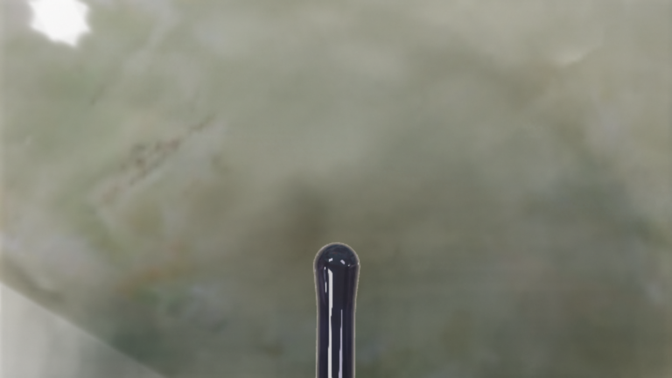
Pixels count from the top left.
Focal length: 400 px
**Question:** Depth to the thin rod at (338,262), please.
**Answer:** 2.7 in

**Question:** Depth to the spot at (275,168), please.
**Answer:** 3.5 in

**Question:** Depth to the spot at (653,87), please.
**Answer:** 3.6 in

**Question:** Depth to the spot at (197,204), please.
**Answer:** 3.4 in

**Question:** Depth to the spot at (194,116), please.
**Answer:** 3.5 in

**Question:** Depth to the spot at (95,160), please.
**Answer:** 3.5 in

